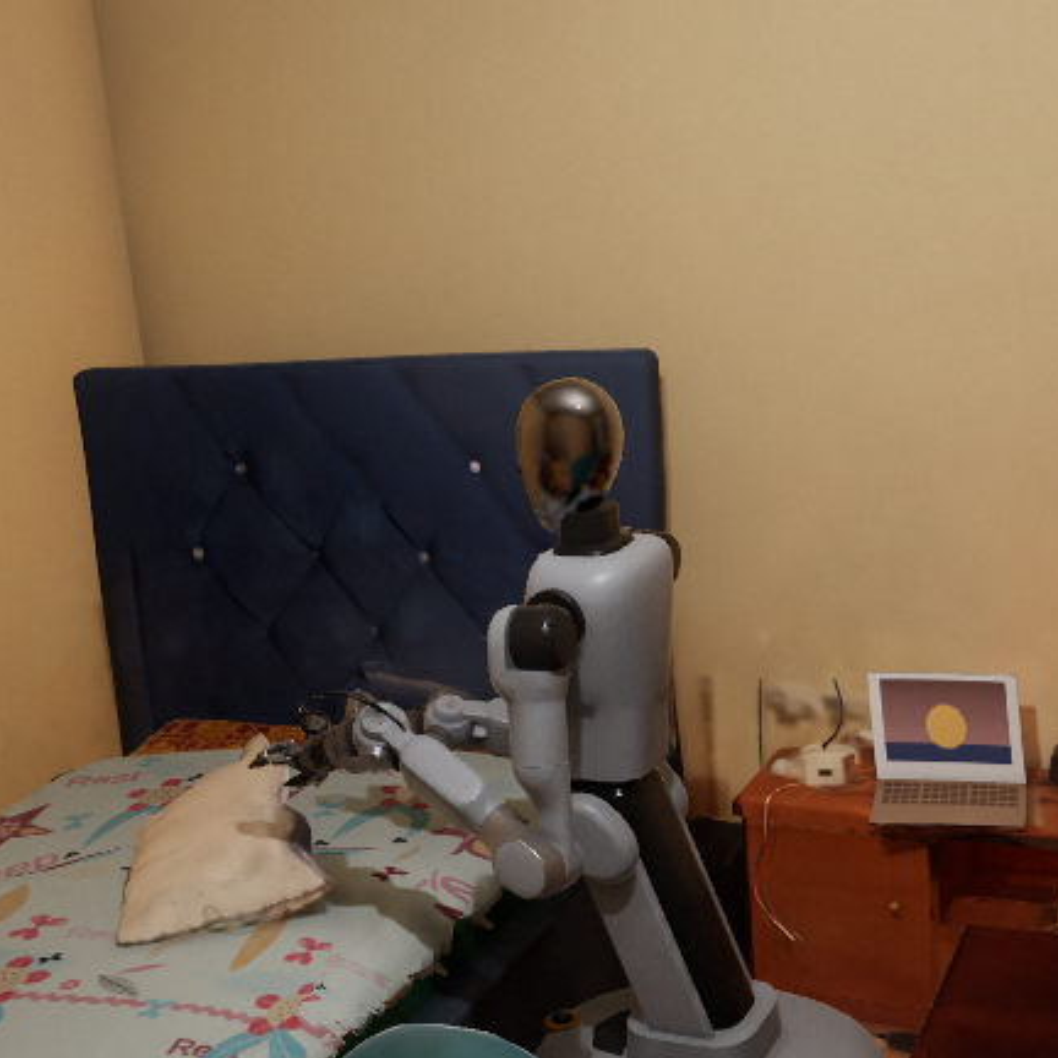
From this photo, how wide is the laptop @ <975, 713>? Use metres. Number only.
0.29
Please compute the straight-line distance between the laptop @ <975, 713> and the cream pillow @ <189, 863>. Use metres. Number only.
1.54
